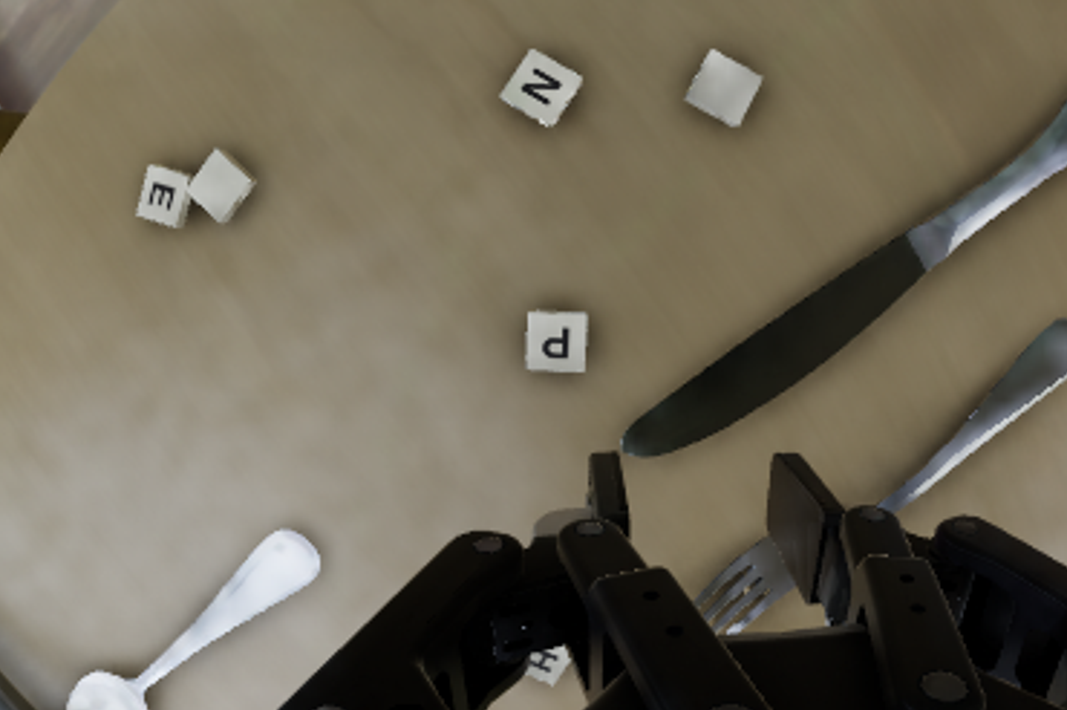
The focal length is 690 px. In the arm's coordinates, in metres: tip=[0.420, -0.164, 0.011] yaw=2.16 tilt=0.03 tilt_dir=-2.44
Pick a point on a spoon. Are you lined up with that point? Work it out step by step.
Spoon: at (292, 561)
Where the gripper would land: (660, 411)
Gap right in the picture ≈ -0.138 m
Gap up in the picture ≈ -0.055 m
Picture right, in the arm's axes = (cos(yaw), sin(yaw)) = (cos(2.16), sin(2.16)) = (-0.556, 0.831)
Picture up, in the arm's axes = (-sin(yaw), cos(yaw)) = (-0.831, -0.556)
Move = gap right × picture right + gap up × picture up = -0.138 × (-0.556, 0.831) + (-0.055) × (-0.831, -0.556) = (0.122, -0.084) m
Goal = tip + move = (0.420, -0.164) + (0.122, -0.084) = (0.542, -0.248) m
Length of the move = √(0.122² + (-0.084)²) = 0.148 m
Lined up (within 0.02 m)? 0.148 ≥ 0.02, so no
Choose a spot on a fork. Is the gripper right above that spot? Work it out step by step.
Fork: at (1051, 367)
Where the gripper would land: (660, 411)
Gap right in the picture ≈ 0.157 m
Gap up in the picture ≈ 0.013 m
Picture right, in the arm's axes = (cos(yaw), sin(yaw)) = (cos(2.16), sin(2.16)) = (-0.556, 0.831)
Picture up, in the arm's axes = (-sin(yaw), cos(yaw)) = (-0.831, -0.556)
Move = gap right × picture right + gap up × picture up = 0.157 × (-0.556, 0.831) + 0.013 × (-0.831, -0.556) = (-0.098, 0.123) m
Goal = tip + move = (0.420, -0.164) + (-0.098, 0.123) = (0.322, -0.041) m
Length of the move = √((-0.098)² + 0.123²) = 0.157 m
Lined up (within 0.02 m)? 0.157 ≥ 0.02, so no
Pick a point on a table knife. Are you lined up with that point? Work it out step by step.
Table knife: at (883, 281)
Where the gripper would land: (660, 411)
Gap right in the picture ≈ 0.077 m
Gap up in the picture ≈ 0.043 m
Picture right, in the arm's axes = (cos(yaw), sin(yaw)) = (cos(2.16), sin(2.16)) = (-0.556, 0.831)
Picture up, in the arm's axes = (-sin(yaw), cos(yaw)) = (-0.831, -0.556)
Move = gap right × picture right + gap up × picture up = 0.077 × (-0.556, 0.831) + 0.043 × (-0.831, -0.556) = (-0.079, 0.040) m
Goal = tip + move = (0.420, -0.164) + (-0.079, 0.040) = (0.341, -0.124) m
Length of the move = √((-0.079)² + 0.040²) = 0.089 m
Lined up (within 0.02 m)? 0.089 ≥ 0.02, so no
